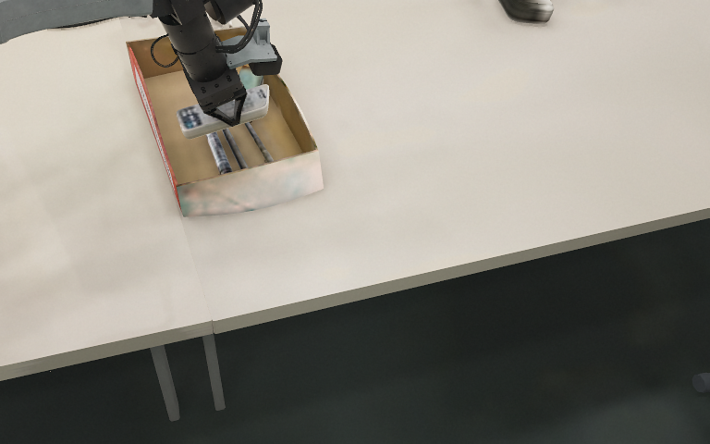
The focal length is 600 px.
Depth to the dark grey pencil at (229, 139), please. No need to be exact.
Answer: Roughly 100 cm.
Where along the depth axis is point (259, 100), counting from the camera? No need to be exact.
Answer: The camera is 93 cm from point (259, 100).
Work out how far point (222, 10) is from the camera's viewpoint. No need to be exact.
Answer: That's 76 cm.
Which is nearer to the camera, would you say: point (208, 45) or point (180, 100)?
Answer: Point (208, 45) is closer to the camera.
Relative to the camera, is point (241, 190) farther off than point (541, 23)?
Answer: No
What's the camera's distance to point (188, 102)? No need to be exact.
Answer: I'd estimate 105 cm.
